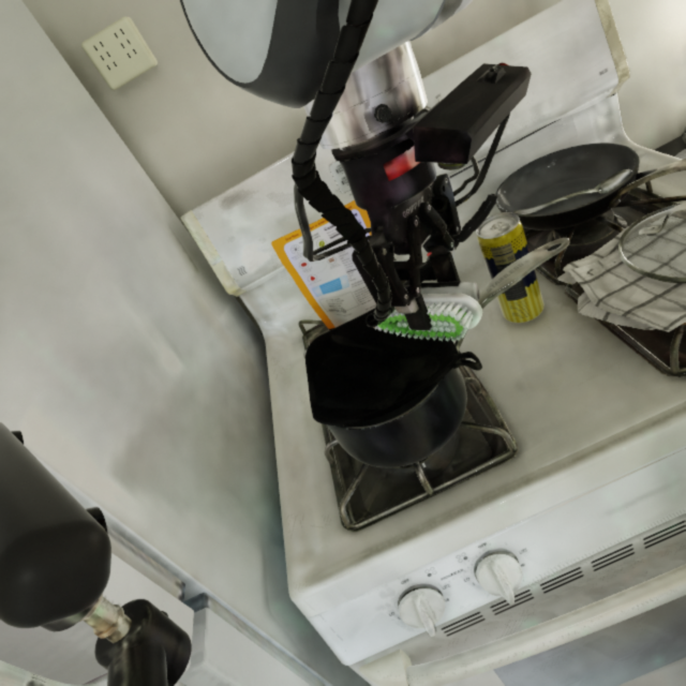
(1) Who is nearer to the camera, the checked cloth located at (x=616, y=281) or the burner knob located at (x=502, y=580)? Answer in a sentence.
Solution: For the checked cloth located at (x=616, y=281) versus the burner knob located at (x=502, y=580), closer to the camera is the burner knob.
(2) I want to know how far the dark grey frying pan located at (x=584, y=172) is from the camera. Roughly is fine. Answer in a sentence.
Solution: From the lens, the dark grey frying pan located at (x=584, y=172) is about 33 inches away.
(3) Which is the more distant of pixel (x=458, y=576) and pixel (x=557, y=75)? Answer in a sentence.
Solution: Comparing how far pixel (x=458, y=576) and pixel (x=557, y=75) are from the camera, the farther is pixel (x=557, y=75).
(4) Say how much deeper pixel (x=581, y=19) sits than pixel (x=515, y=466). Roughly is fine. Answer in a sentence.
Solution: From the viewpoint, pixel (x=581, y=19) is farther than pixel (x=515, y=466) by approximately 10 inches.
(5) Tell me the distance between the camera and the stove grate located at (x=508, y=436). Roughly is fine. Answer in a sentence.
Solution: The camera is separated from the stove grate located at (x=508, y=436) by 21 inches.
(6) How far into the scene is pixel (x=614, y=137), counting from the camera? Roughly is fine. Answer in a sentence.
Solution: The estimated depth of pixel (x=614, y=137) from the camera is 35 inches.
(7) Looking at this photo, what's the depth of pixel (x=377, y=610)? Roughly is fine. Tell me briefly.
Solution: Pixel (x=377, y=610) is at a depth of 22 inches.
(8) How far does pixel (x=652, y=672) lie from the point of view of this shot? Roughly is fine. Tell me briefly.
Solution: Looking through the camera, pixel (x=652, y=672) is about 30 inches away.
